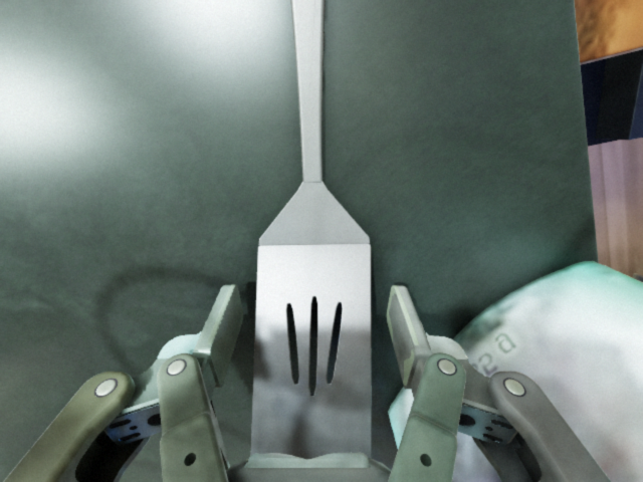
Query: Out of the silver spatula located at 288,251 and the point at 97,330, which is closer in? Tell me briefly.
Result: The silver spatula located at 288,251 is in front.
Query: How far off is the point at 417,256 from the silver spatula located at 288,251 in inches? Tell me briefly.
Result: I get 2.5 inches.
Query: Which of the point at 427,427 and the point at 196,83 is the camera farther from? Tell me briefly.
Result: Probably the point at 196,83.
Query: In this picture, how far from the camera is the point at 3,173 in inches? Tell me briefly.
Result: The camera is 4.9 inches from the point at 3,173.
